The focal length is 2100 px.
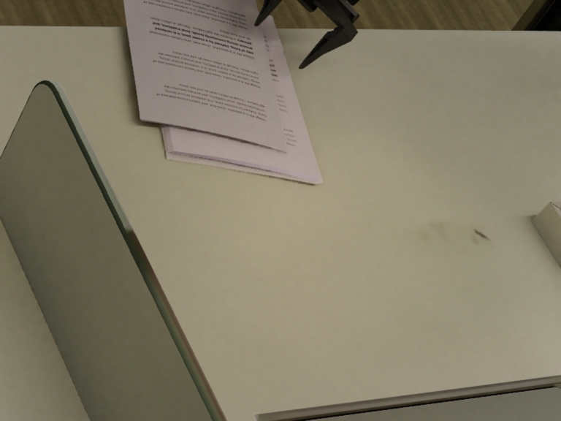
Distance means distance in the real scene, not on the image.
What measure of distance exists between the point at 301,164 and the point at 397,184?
15.7cm

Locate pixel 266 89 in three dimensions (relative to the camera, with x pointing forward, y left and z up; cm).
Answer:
(279.7, 1.9, 16.1)

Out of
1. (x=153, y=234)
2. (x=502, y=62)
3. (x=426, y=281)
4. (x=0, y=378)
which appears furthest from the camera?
(x=502, y=62)

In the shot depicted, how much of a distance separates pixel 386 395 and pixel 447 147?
0.50 metres

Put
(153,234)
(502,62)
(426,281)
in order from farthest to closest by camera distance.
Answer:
(502,62)
(426,281)
(153,234)

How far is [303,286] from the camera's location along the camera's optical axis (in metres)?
2.60

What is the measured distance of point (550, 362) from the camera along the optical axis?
2726 millimetres

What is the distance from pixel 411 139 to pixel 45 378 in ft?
2.57

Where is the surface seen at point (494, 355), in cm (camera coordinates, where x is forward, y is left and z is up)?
(268.4, -27.4, -18.6)

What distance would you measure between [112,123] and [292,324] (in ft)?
1.14

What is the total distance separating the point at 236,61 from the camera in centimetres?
280.6

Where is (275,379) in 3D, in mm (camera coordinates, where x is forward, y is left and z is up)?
(2475, 6, -200)

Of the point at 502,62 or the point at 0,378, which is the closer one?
the point at 0,378

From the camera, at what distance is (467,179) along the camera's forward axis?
2.90 metres

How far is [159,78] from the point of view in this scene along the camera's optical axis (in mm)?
2707

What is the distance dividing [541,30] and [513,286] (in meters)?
0.81

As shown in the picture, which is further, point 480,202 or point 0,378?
point 480,202

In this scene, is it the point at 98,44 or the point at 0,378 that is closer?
the point at 0,378

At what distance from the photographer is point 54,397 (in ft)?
7.57

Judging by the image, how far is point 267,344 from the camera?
8.227 feet

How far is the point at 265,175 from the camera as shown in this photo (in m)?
2.71

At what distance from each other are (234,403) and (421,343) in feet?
1.05

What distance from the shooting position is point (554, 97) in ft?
10.27
